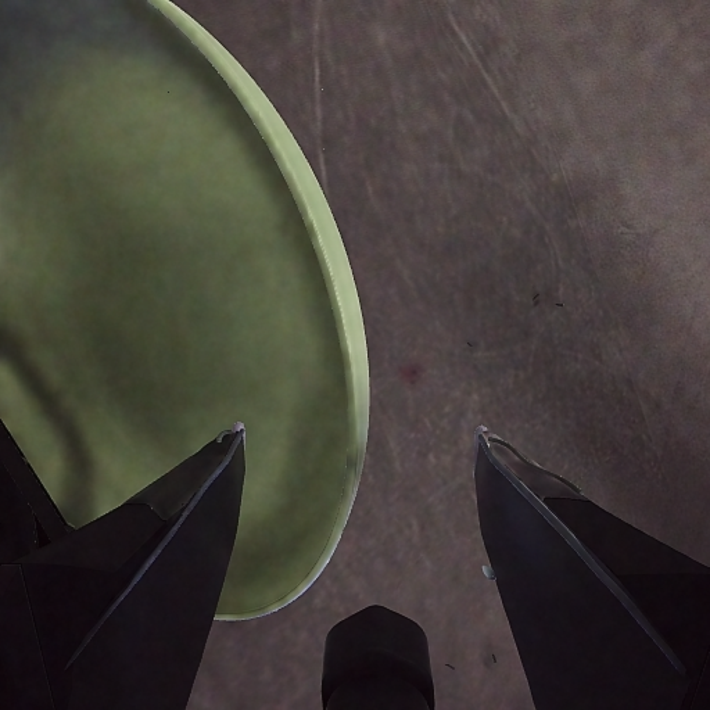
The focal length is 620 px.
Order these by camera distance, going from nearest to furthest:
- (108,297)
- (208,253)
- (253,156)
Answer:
1. (253,156)
2. (208,253)
3. (108,297)

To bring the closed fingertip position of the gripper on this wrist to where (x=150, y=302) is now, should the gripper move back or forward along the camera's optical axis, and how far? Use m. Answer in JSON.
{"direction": "forward", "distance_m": 0.065}

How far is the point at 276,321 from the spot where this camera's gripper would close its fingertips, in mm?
50

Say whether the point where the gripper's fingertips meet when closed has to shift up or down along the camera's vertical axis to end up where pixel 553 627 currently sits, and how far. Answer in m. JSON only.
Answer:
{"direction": "down", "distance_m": 0.020}

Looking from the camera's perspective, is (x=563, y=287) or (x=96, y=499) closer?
(x=96, y=499)

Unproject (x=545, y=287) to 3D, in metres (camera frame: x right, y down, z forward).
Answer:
(0.104, -0.037, 0.338)

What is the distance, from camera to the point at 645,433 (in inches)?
12.68

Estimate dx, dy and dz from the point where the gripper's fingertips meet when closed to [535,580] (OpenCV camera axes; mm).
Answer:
(28, 16, -35)

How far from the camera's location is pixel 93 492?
243 mm

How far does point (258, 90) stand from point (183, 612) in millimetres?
100

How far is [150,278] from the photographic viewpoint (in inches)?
7.65

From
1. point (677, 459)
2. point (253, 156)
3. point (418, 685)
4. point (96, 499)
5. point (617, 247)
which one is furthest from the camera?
point (617, 247)

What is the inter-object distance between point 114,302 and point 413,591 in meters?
0.174

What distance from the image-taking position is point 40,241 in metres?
0.225

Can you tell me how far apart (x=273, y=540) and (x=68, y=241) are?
124mm

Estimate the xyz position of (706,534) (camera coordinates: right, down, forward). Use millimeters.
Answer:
(177, 90, 311)

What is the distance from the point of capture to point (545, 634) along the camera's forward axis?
0.095 meters

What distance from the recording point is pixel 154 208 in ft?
0.598

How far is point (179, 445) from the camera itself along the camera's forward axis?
0.707 feet

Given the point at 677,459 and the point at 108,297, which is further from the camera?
the point at 677,459

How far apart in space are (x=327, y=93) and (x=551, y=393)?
0.675ft

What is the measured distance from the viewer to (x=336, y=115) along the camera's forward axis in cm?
34.5

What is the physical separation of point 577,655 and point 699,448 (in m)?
0.285

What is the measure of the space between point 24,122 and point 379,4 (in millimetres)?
255

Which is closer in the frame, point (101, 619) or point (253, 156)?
point (101, 619)

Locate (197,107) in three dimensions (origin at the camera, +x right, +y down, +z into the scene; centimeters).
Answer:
(-4.1, -6.4, 15.9)

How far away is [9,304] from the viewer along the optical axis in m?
0.244
